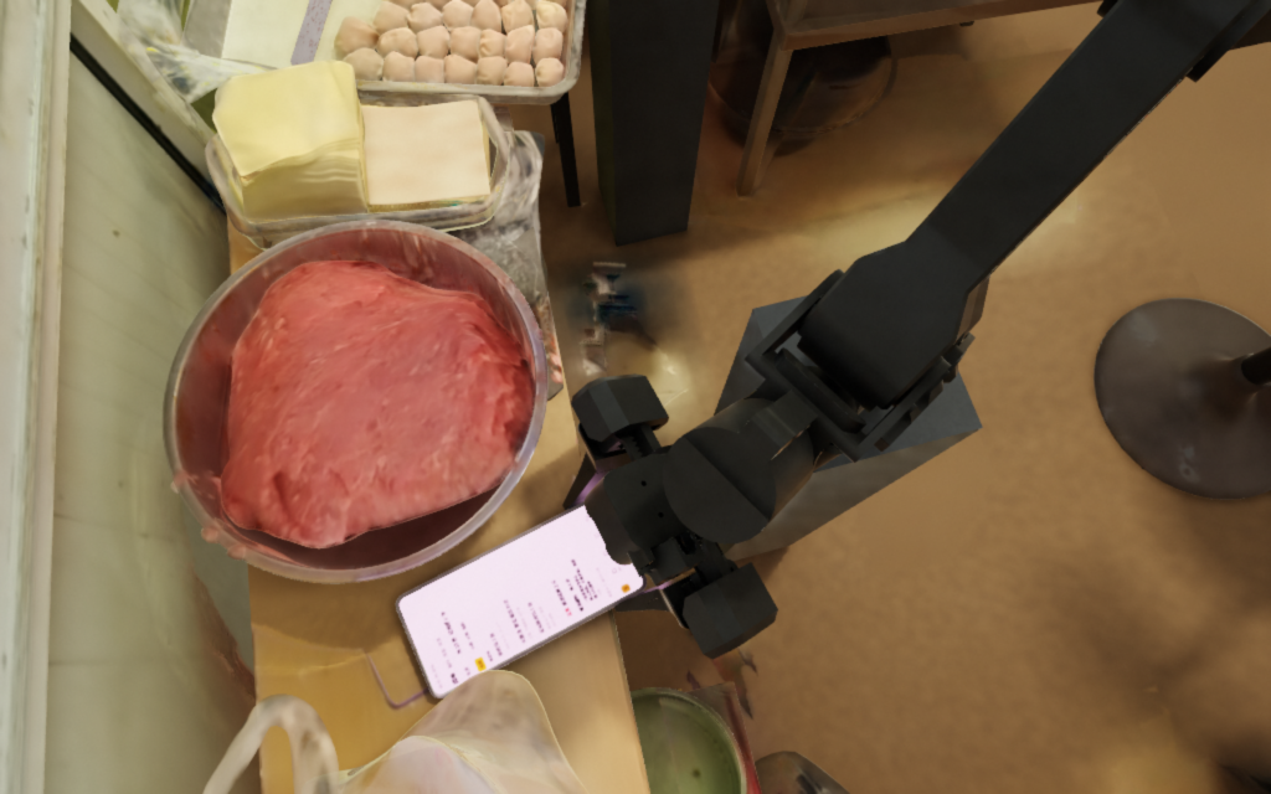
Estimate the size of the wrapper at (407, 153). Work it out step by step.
Physical size ≈ 9.2 cm
Edge pixels: (365, 156), (483, 148)
Size in pixels = √((483 - 365)² + (156 - 148)²) = 118 px
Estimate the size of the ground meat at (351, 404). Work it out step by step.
Physical size ≈ 20.8 cm
Edge pixels: (230, 393), (529, 422)
Size in pixels = √((529 - 230)² + (422 - 393)²) = 300 px
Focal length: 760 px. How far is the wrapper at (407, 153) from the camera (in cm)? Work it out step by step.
Distance = focal length × physical size / size in pixels = 760 × 9.2 / 118 = 59.3 cm
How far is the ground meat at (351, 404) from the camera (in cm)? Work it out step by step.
Distance = focal length × physical size / size in pixels = 760 × 20.8 / 300 = 52.7 cm
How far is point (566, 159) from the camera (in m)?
1.33
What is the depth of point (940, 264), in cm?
35.6
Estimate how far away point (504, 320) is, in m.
0.57
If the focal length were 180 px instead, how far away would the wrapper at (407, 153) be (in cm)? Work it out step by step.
Distance = focal length × physical size / size in pixels = 180 × 9.2 / 118 = 14.0 cm
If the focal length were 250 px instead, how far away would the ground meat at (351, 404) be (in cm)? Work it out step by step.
Distance = focal length × physical size / size in pixels = 250 × 20.8 / 300 = 17.3 cm
